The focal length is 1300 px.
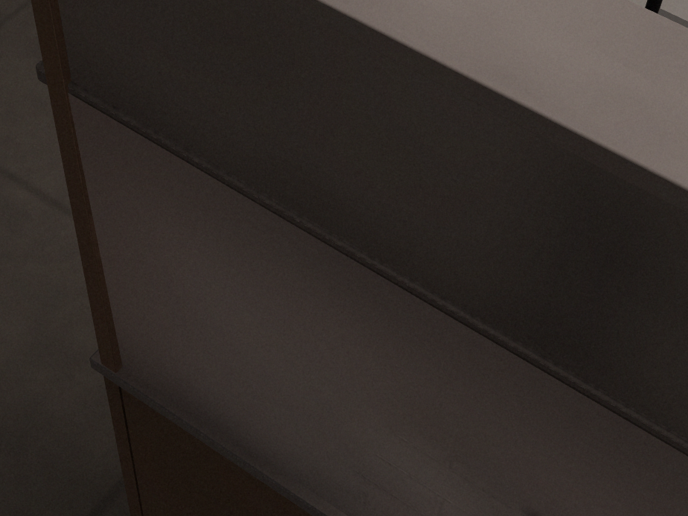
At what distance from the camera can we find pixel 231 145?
0.628m

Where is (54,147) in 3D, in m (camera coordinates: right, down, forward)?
(-0.382, -0.145, 1.709)

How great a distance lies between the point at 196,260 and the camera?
0.723 m

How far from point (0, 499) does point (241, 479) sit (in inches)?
23.45

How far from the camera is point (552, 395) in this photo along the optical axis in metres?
0.597

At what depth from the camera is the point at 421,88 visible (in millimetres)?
517

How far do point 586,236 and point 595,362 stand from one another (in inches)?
3.07

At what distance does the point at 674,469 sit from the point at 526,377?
0.077 meters

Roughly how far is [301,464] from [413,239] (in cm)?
29.1

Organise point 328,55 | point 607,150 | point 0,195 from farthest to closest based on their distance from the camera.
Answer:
point 0,195
point 328,55
point 607,150

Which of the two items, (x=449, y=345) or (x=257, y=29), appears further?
(x=449, y=345)

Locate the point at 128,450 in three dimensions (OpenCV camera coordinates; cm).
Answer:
(-16.6, 14.8, 99.9)

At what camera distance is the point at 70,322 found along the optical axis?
154.8 centimetres

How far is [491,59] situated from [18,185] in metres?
1.270

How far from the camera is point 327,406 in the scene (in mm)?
753

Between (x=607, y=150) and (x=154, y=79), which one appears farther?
(x=154, y=79)

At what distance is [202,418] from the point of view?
2.908 ft

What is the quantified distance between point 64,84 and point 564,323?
0.291 m

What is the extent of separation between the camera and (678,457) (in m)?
0.571

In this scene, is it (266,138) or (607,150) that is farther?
(266,138)

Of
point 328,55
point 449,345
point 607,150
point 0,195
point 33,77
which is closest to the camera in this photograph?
point 607,150

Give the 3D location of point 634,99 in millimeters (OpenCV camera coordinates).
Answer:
(108, -59, 482)

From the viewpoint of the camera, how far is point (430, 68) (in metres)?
0.495
